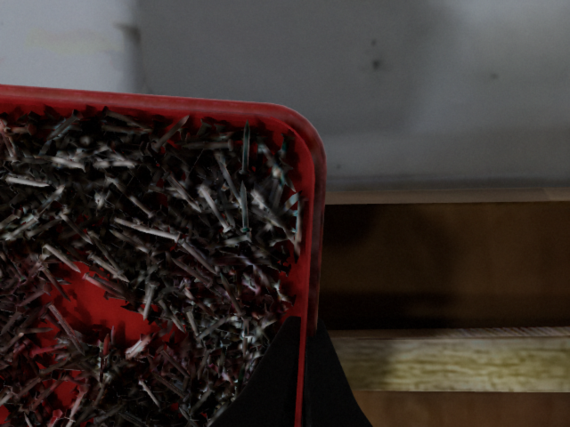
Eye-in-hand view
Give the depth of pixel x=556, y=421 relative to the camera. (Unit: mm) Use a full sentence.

The depth of pixel x=556, y=421 is 161 mm.

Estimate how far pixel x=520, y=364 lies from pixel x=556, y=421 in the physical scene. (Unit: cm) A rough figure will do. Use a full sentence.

Pixel x=520, y=364 lies at a distance from pixel x=556, y=421 of about 3 cm.

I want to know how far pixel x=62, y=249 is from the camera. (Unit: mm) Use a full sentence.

The camera sees pixel x=62, y=249 at a depth of 116 mm.

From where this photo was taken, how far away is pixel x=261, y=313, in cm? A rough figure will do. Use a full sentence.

The range from the camera to pixel x=261, y=313 is 11 cm.

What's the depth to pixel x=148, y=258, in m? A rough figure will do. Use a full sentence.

The distance between the lens and pixel x=148, y=258 is 0.11 m.

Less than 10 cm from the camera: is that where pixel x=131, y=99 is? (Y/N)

Y.

